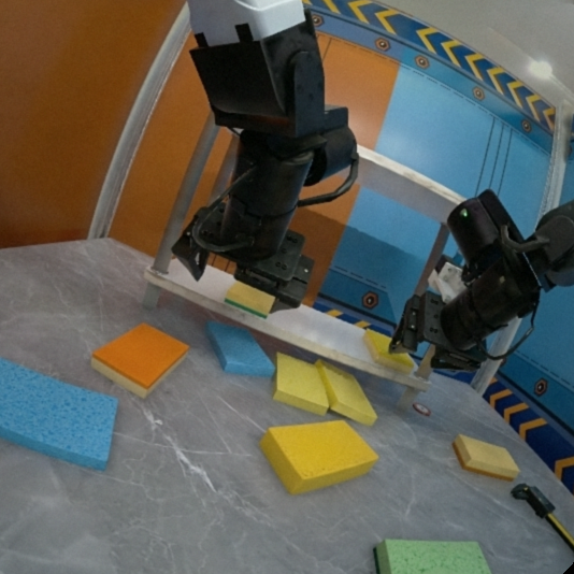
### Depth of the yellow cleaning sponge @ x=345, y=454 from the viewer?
27.9 cm

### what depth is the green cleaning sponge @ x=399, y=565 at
16.2 cm

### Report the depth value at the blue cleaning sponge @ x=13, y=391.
16.6 cm

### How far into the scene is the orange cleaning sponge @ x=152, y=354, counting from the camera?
31.7 cm

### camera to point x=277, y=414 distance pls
35.2 cm

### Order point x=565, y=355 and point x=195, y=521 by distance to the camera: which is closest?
point x=195, y=521

